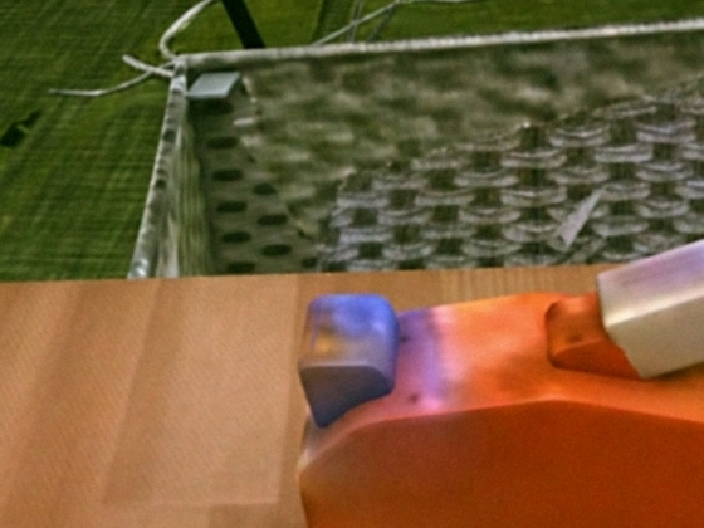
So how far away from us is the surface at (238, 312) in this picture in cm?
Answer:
33.7 cm
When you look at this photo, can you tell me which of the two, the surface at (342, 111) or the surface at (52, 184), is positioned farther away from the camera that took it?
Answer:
the surface at (52, 184)
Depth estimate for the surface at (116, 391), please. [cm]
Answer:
31.1 cm
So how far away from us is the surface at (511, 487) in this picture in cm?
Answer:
21.4 cm
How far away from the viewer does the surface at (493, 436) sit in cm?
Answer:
20.8 cm
